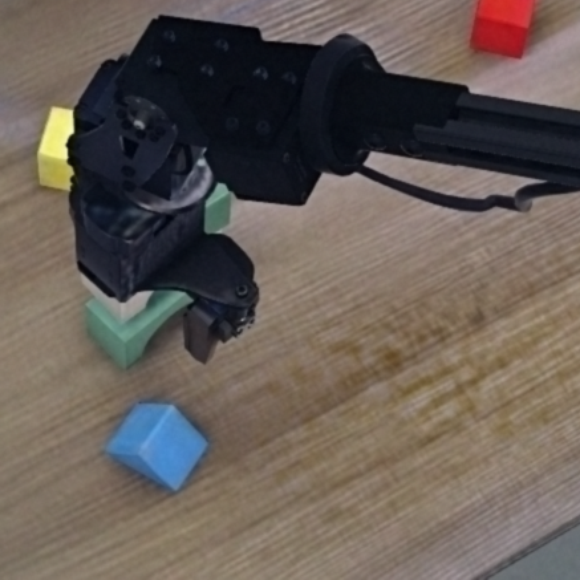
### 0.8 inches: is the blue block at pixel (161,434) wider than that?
Yes.

